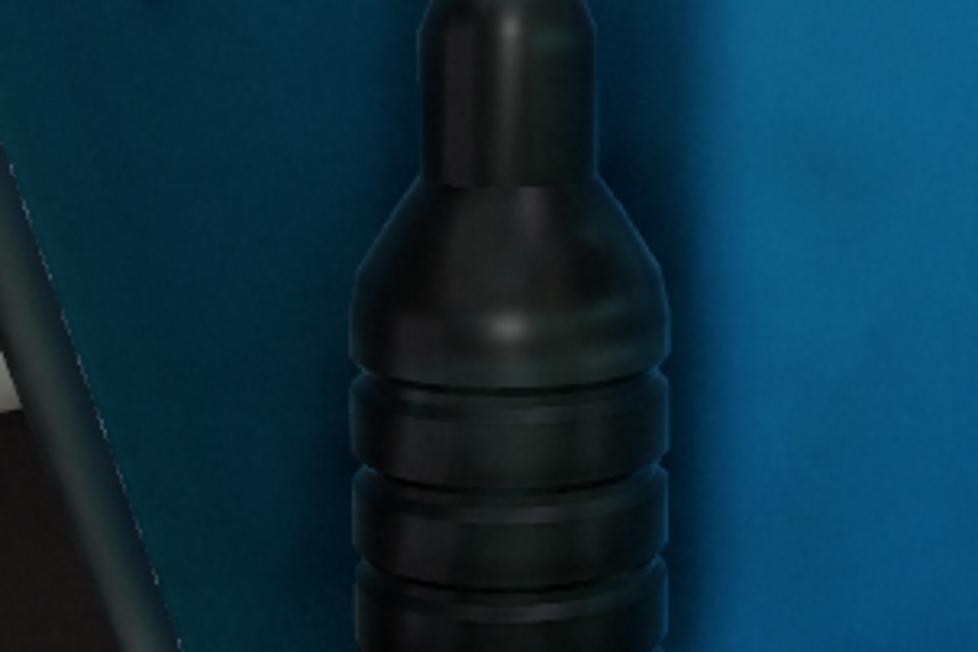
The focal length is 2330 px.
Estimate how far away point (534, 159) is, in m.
0.11
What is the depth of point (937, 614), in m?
0.12
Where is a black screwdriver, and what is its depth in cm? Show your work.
Location: (482, 295)
Opposite edges: (349, 319), (667, 319)
Apparent size = 667 - 349 = 318 px
Real size ≈ 1.5 cm
Depth = focal length · real size / apparent size = 2330 · 1.5 / 318 = 11.0 cm
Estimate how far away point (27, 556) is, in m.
0.87
